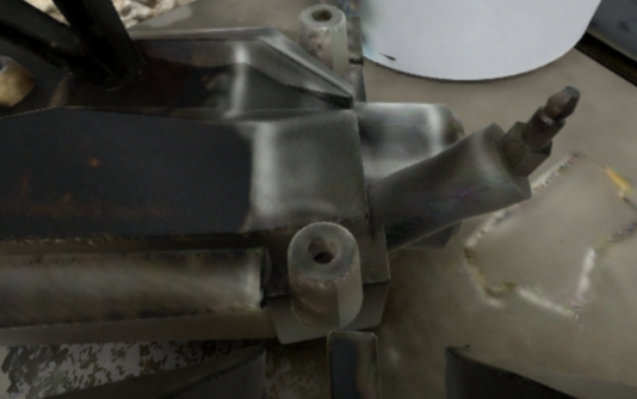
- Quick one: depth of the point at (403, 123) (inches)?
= 4.8
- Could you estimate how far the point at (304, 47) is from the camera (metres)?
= 0.138
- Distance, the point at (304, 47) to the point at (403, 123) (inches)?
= 1.7
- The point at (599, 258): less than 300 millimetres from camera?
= Yes
